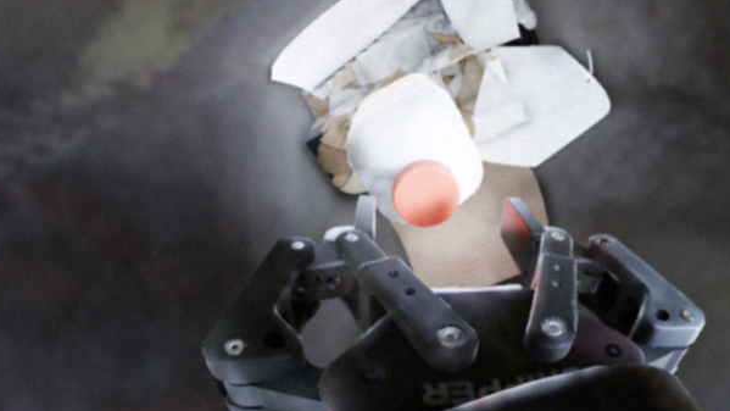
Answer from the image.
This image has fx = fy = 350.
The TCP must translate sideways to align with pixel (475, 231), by 3.9 cm right.
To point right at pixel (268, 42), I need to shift 12.6 cm left and 8.9 cm up.
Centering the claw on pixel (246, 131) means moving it 14.1 cm left and 1.7 cm up.
